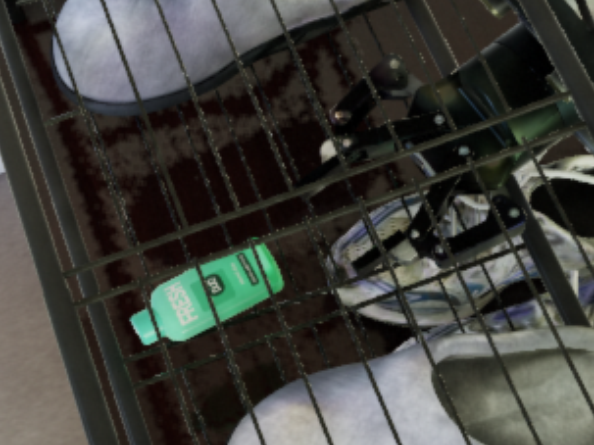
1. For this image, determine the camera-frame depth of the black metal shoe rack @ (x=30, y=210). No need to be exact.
The z-distance from the camera to the black metal shoe rack @ (x=30, y=210) is 53 cm.
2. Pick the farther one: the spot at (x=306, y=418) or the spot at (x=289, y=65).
As for the spot at (x=306, y=418) and the spot at (x=289, y=65), the farther away is the spot at (x=289, y=65).
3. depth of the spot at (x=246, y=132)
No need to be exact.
Measured from the camera, the spot at (x=246, y=132) is 90 cm away.
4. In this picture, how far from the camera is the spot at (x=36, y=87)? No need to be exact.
The estimated depth of the spot at (x=36, y=87) from the camera is 92 cm.
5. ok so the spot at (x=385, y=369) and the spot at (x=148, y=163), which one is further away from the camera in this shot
From the camera's viewpoint, the farther of the spot at (x=385, y=369) and the spot at (x=148, y=163) is the spot at (x=148, y=163).
